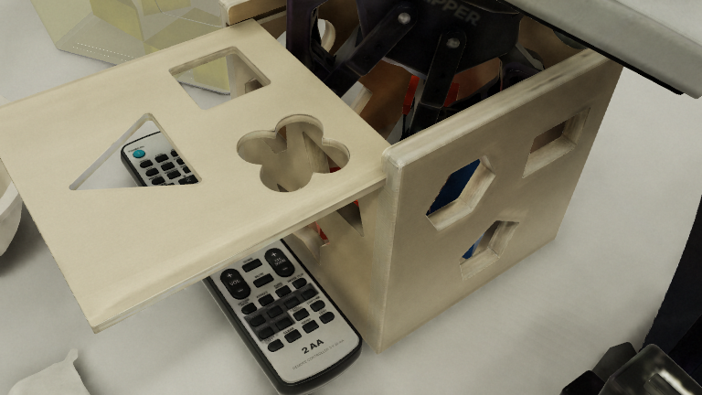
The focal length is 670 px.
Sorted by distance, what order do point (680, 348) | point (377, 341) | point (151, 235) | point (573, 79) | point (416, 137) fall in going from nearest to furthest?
1. point (151, 235)
2. point (416, 137)
3. point (573, 79)
4. point (377, 341)
5. point (680, 348)

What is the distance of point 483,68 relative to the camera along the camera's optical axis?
389 mm

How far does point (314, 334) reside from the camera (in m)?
0.340

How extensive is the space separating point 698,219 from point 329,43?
1.307 m

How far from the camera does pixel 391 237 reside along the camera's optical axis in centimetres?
28.5

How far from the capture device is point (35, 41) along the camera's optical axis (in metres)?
0.537

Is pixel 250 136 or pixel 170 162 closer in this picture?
pixel 250 136

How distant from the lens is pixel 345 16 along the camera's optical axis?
1.223ft

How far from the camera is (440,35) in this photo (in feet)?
1.033

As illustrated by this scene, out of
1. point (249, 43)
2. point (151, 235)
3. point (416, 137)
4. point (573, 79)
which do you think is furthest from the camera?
point (249, 43)

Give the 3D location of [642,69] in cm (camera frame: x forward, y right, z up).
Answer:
(22.4, 9.7, 4.3)

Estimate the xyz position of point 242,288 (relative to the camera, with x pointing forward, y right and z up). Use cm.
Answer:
(35.5, -5.7, -4.8)

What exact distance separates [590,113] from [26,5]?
47.8cm

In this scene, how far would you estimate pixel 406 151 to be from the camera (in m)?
0.258

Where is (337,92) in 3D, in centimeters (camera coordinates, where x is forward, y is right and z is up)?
(33.9, -0.7, 5.3)

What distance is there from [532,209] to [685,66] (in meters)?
0.152

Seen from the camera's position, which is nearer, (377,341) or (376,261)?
(376,261)

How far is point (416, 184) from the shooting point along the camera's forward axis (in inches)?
10.59

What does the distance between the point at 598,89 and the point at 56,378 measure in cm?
29.4

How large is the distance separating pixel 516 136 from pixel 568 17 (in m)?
0.089

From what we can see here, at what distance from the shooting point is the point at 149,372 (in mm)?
346

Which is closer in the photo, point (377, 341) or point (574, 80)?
point (574, 80)

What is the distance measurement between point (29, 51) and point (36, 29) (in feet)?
0.100
